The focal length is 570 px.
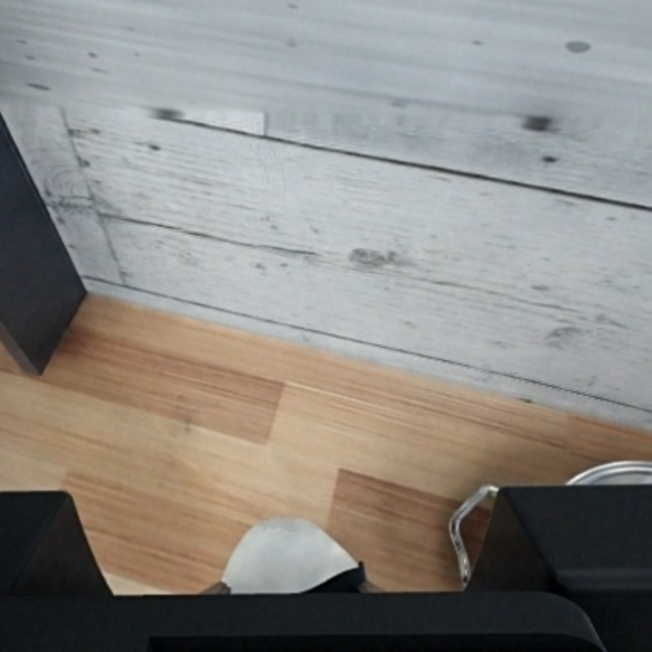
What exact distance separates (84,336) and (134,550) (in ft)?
0.318

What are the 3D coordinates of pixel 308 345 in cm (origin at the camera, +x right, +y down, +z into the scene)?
(-0.9, 0.9, 26.3)

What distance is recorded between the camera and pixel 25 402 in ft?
0.780

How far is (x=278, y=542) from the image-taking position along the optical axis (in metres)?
0.137

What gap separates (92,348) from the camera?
0.830 feet

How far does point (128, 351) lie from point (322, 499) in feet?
0.348

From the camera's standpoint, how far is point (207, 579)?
8.33 inches

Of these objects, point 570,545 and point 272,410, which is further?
point 272,410

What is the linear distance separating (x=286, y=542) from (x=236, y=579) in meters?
0.014

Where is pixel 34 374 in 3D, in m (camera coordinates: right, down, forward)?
(-0.128, 0.022, 0.244)

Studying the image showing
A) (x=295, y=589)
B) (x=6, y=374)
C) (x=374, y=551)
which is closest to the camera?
(x=295, y=589)

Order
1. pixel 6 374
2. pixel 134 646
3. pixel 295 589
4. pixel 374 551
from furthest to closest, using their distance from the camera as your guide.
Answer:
pixel 6 374, pixel 374 551, pixel 295 589, pixel 134 646

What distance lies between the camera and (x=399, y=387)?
10.08 inches

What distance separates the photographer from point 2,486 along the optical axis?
22.0 centimetres

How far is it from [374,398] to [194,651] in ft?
0.714

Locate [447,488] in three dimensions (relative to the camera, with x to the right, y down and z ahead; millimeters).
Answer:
(47, 64, 236)

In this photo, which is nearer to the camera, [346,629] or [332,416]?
[346,629]

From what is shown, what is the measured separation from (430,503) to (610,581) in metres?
0.197

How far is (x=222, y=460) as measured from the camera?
233mm

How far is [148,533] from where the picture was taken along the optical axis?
0.217 metres

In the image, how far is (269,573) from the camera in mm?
132

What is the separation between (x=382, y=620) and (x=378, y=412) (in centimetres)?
21.3

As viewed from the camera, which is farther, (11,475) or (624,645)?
(11,475)
